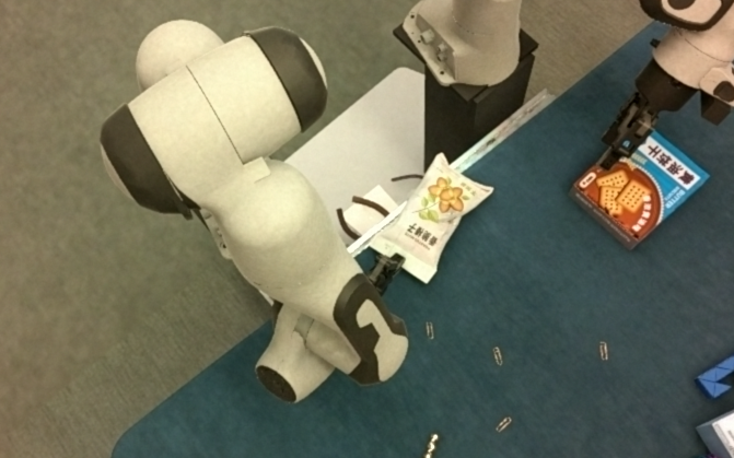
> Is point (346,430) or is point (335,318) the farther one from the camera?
Of the two, point (346,430) and point (335,318), the farther is point (346,430).
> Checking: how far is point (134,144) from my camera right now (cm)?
Looking through the camera, point (134,144) is about 65 centimeters away.
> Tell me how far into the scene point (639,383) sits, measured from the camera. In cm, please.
Point (639,383) appears at a camera distance of 123 centimeters.
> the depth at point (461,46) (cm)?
From the lens, point (461,46) is about 132 centimeters away.
